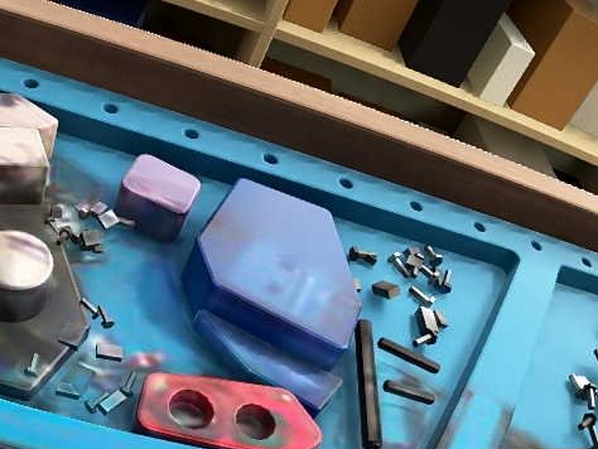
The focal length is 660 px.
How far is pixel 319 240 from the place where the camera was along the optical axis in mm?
100

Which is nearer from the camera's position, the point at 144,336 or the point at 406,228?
the point at 144,336

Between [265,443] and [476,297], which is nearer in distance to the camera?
[265,443]

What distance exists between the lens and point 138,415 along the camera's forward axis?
2.80 inches

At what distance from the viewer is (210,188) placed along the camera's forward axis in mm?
113

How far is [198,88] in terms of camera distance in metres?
0.11

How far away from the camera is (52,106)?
0.342 ft

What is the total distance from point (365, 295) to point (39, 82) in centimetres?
6.7

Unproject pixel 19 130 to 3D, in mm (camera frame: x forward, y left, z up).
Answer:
(89, 41, 13)

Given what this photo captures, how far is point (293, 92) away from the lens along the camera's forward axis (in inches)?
4.69

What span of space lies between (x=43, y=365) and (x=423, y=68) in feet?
3.56

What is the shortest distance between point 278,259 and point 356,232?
31 millimetres

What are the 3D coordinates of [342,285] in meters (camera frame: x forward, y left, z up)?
(0.094, -0.006, -0.009)

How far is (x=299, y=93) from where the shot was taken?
0.12m

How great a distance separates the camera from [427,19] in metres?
1.05

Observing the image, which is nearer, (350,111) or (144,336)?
(144,336)

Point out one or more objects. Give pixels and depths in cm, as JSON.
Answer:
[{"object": "blue hexagonal block", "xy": [263, 255], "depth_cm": 9.2}, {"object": "short metallic cylinder", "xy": [19, 294], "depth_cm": 7.1}]

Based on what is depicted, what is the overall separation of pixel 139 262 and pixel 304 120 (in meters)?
0.04
